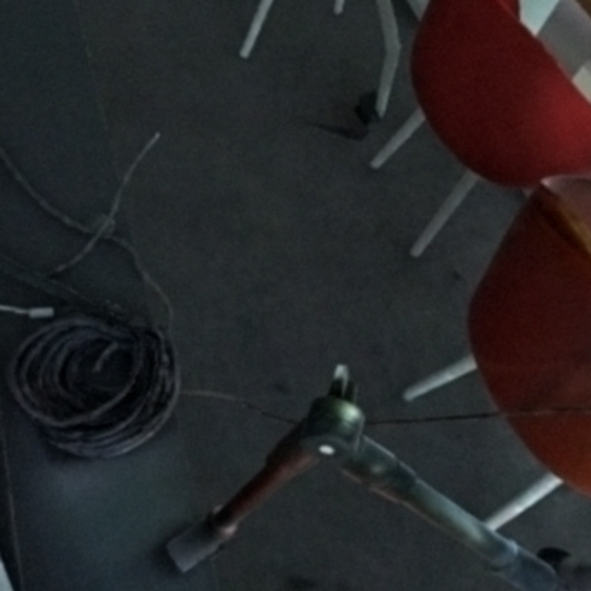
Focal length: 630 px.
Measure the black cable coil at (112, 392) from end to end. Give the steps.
Physical size ~ 15.4 cm
Endpoints: (41, 321), (153, 433)
Size in pixels = sqrt((153 - 41)**2 + (433 - 321)**2) = 158 px
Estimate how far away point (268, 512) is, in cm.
142.9
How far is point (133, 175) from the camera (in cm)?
189.4
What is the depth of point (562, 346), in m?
1.006
